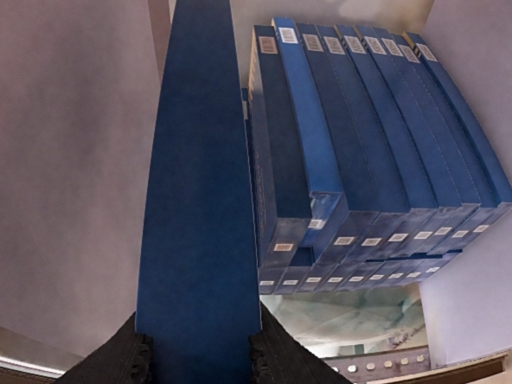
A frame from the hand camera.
- sideways and up-down fingertip shift to the stacked carton at x=384, y=66: right by 7.8 inches; up by 2.3 inches
- the stacked carton at x=384, y=66 along-axis distance ahead of gripper: 10.9 inches
